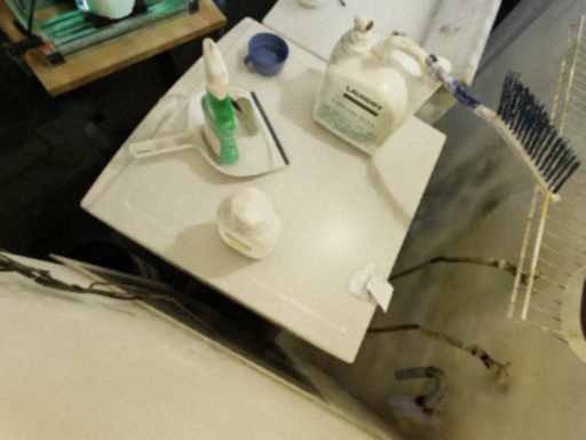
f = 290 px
1. Which is further off, the large white detergent jug at (365, 85) or the white bottle at (263, 242)?
large white detergent jug
2. Which one is less deep in the scene, the spot at (444, 89) or the green spray bottle at (224, 150)?
green spray bottle at (224, 150)
3. Estimate depth: the spot at (255, 190). (in centimeters)
46.3
4. How far does the spot at (189, 65) lie from the point of view of this shot? (in centimeters)
195.0
5. Depth ordering question: the spot at (167, 408) in front of the spot at (219, 102) relative to the camera? Reply YES or NO.
YES.
6. Checking: how far is the spot at (355, 351) from my camera right now? (in centimeters)
64.0
7. Can you measure the large white detergent jug at (365, 85) to the green spray bottle at (224, 150)? (in centimeters)
32.8
